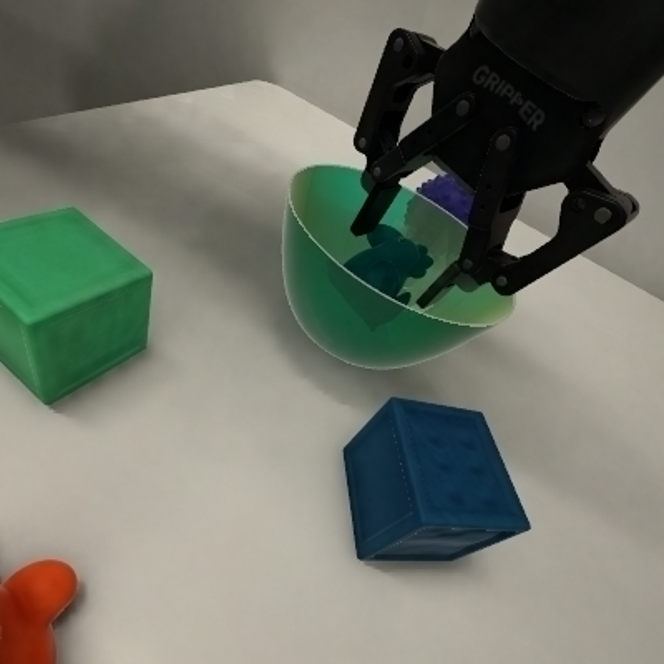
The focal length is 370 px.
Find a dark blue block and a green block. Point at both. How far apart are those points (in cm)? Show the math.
Dark blue block: pixel (463, 498), depth ≈ 14.9 cm
Green block: pixel (87, 316), depth ≈ 15.0 cm
Difference in the image plane ≈ 16.8 cm
Depth difference = 15.0 − 14.9 = 0.1 cm
Distance = √(difference in the image plane² + depth difference²) = √(16.8² + 0.1²) = 16.8 cm
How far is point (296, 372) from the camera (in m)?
0.231
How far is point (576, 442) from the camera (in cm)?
29.0
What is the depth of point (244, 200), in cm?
34.8
